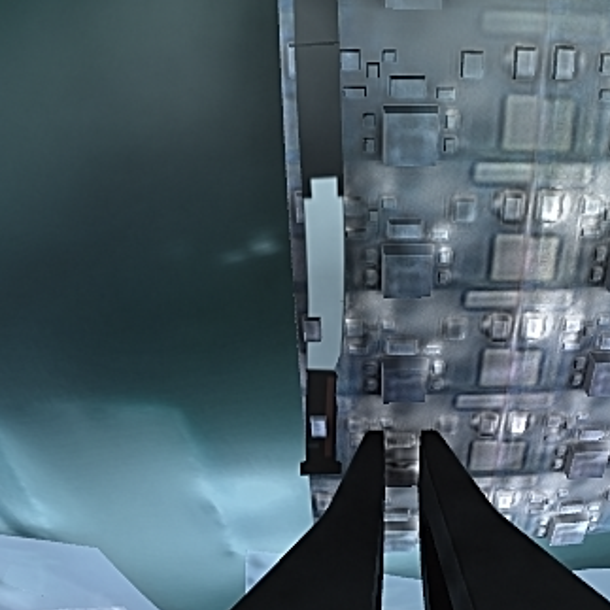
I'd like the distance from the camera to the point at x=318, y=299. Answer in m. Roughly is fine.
0.12 meters.
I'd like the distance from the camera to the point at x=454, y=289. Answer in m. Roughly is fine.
0.11 meters.
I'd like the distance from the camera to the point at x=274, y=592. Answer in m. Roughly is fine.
0.08 meters.
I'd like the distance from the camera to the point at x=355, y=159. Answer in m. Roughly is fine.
0.10 meters.
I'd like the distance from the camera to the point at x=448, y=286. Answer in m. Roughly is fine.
0.11 meters.
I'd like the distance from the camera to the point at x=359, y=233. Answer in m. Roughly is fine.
0.11 meters.
